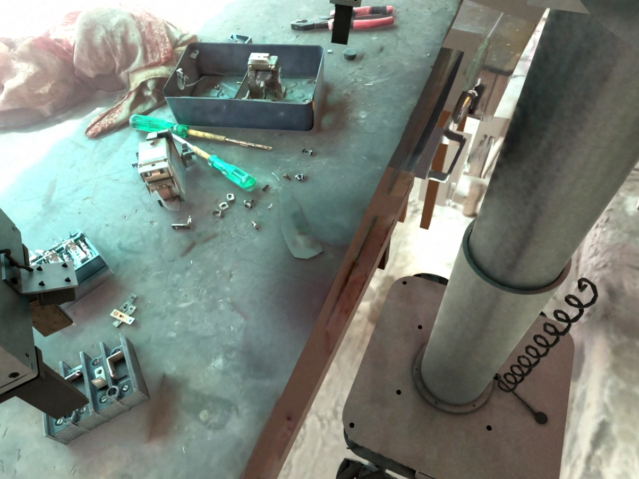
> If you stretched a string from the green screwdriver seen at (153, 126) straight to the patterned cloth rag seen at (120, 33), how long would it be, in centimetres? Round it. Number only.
19
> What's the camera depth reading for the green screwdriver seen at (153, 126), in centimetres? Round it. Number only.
68
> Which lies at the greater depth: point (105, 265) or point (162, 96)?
point (162, 96)
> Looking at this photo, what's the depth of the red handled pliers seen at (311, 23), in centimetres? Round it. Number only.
83
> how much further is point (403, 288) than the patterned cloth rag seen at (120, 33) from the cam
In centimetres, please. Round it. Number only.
55
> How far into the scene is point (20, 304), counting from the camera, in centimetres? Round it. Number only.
30
